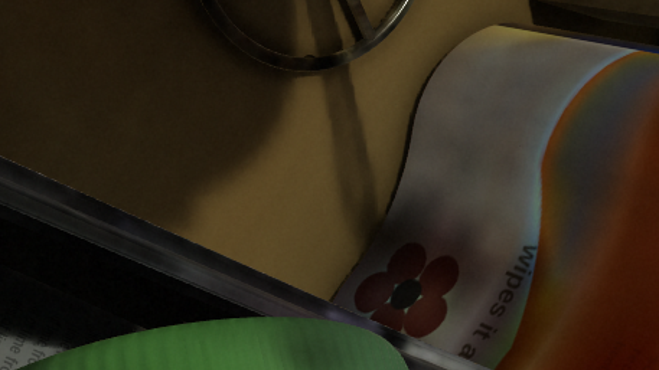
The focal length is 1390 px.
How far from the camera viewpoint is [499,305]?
61.3cm

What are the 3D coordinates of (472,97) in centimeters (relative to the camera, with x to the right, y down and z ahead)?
(6.5, -4.0, 65.9)

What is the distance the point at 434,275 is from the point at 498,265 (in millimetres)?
36

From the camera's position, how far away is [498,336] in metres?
0.604

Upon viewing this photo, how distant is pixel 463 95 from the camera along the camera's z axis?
66.3 cm

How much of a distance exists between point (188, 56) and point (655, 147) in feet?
0.651

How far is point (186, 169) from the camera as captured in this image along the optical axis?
0.624 meters

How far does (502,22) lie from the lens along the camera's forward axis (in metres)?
0.712

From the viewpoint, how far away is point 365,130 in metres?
0.678

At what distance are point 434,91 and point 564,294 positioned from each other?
0.134 m

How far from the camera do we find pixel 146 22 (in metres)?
0.596

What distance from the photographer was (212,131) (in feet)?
2.060

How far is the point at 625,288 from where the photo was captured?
57.1 cm

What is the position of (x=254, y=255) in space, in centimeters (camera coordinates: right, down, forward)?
(-3.5, 3.3, 65.6)

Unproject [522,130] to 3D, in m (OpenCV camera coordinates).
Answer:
(0.084, -0.024, 0.628)
